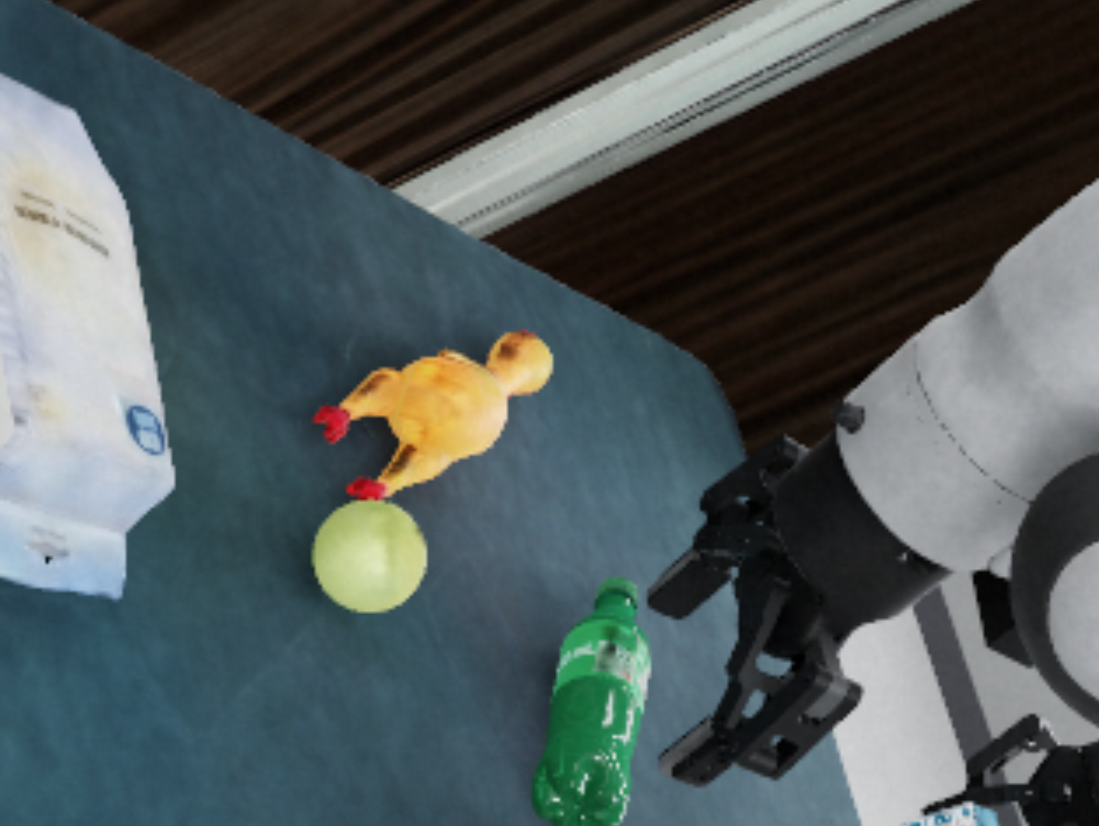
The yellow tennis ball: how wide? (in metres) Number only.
0.06
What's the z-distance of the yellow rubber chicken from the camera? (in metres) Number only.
1.40
